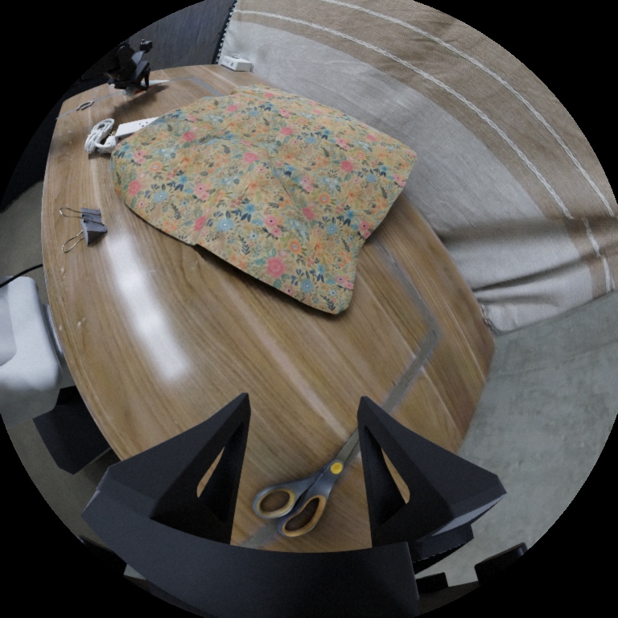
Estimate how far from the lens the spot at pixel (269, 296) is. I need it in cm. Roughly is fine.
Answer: 26
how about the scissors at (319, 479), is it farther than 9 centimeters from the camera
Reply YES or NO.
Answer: YES
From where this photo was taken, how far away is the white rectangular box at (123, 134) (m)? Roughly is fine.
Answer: 0.19
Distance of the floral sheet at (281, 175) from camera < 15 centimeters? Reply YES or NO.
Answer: NO
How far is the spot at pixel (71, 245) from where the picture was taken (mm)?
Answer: 167
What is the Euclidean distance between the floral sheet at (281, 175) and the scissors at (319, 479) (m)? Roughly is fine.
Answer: 0.40
